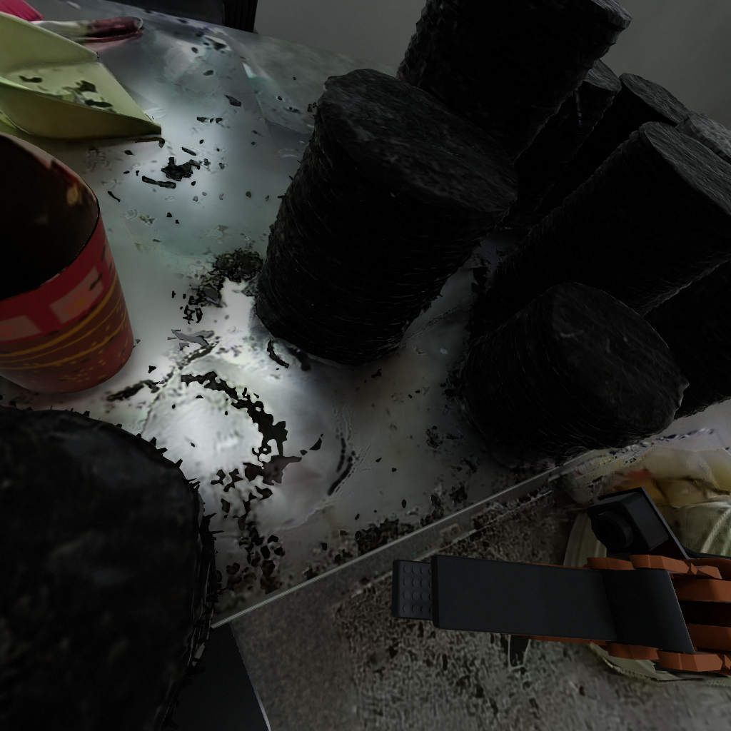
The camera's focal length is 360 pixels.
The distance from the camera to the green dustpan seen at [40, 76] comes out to 58 cm.
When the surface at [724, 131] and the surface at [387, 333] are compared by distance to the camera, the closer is the surface at [387, 333].
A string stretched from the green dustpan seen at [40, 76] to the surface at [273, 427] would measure 71 cm.
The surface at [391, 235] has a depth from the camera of 32 cm.
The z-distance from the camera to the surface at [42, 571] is 17 cm.
